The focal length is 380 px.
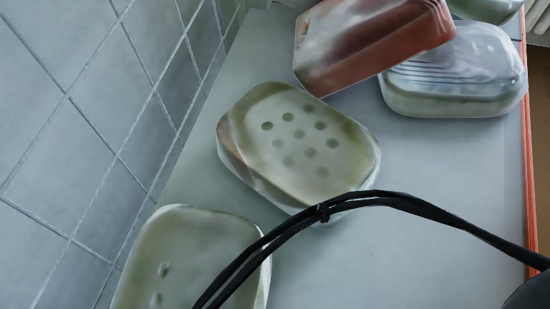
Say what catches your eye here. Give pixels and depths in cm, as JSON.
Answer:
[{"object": "dish", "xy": [277, 145], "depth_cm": 30.0}]

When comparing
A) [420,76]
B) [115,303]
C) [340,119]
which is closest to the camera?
[115,303]

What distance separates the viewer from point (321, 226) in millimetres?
285

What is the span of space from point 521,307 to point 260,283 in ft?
0.478

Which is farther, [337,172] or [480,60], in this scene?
[480,60]

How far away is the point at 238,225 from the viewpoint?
0.856 feet

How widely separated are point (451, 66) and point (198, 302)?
286mm

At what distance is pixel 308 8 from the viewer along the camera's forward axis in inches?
15.06

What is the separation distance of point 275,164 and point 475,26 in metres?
0.241

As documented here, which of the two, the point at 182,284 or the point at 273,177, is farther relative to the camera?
the point at 273,177

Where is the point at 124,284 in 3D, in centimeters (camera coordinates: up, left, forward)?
(-8.4, 9.7, 24.6)

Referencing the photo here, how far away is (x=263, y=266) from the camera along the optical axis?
0.809 ft

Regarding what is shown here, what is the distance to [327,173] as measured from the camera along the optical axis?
0.935 ft

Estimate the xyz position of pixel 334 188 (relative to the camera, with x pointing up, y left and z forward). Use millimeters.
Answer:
(-25, -44, 278)

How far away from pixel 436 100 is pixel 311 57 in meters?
0.115

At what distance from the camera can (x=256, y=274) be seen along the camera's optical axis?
24.2cm

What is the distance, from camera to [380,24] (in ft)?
1.002

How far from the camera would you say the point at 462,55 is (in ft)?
1.135
